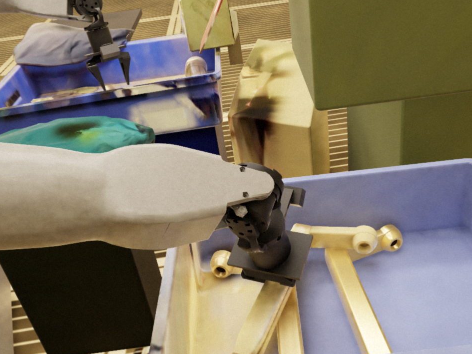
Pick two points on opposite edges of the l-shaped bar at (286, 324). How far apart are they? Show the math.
True span ≈ 3.3 cm
Edge pixels: (276, 326), (300, 323)
Span in pixels = √((300 − 276)² + (326 − 323)²) = 24 px
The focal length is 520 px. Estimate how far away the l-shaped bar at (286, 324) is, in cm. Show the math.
Distance from the camera = focal length × true span / span in pixels = 520 × 3.3 / 24 = 71.5 cm
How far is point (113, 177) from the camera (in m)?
0.51
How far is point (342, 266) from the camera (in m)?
0.80
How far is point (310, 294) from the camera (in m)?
0.81
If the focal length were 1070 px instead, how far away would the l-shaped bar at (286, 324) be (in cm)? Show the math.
Distance from the camera = focal length × true span / span in pixels = 1070 × 3.3 / 24 = 147.1 cm
